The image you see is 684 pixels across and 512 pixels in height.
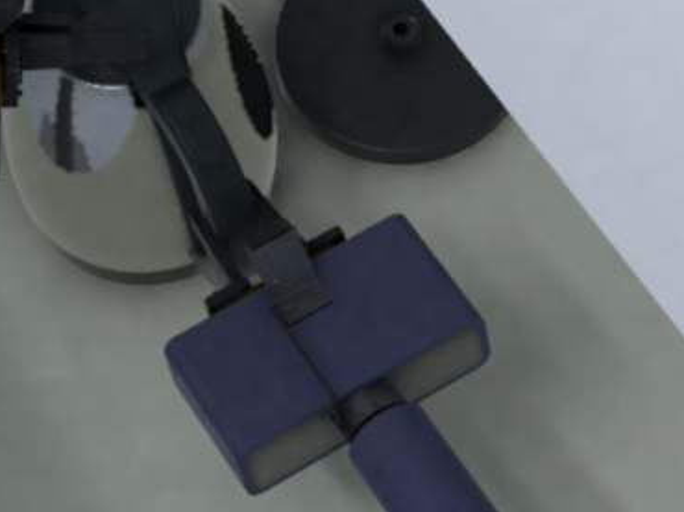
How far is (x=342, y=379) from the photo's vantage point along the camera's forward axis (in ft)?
5.07

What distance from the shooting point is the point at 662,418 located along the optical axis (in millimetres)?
1740

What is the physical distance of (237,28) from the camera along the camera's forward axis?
1.68 meters

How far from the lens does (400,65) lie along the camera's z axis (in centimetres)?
182.8

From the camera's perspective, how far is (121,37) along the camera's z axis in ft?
4.97

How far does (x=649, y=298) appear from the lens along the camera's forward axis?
1.77 metres

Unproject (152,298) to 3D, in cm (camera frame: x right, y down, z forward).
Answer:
(-11.3, 2.5, 178.6)

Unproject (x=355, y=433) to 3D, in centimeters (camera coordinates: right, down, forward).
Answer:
(0.7, 9.2, 154.3)

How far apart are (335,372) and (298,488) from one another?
0.20 metres

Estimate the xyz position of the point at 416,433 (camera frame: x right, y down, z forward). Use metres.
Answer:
(0.038, 0.091, 1.523)

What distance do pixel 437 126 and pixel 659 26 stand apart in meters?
0.92

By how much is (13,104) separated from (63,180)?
17.2 cm

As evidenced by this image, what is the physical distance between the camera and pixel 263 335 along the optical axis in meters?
1.57

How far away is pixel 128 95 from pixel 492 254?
11.06 inches

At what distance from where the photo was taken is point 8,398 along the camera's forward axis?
1762mm

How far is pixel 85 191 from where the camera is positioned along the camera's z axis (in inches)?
66.34

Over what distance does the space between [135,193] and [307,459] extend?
20.6cm
